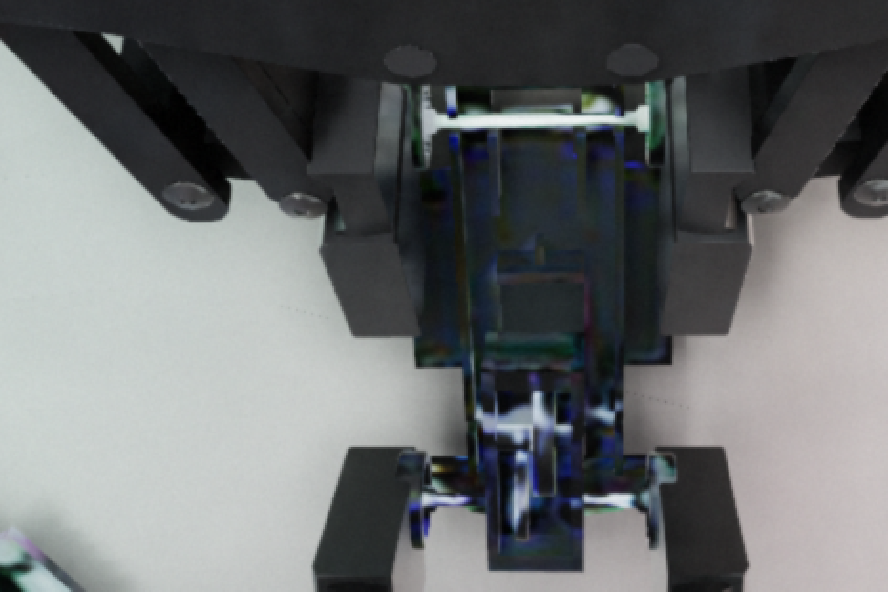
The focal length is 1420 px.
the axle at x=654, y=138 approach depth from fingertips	0.012 m
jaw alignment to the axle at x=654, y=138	0.012 m to the right and 0.040 m up
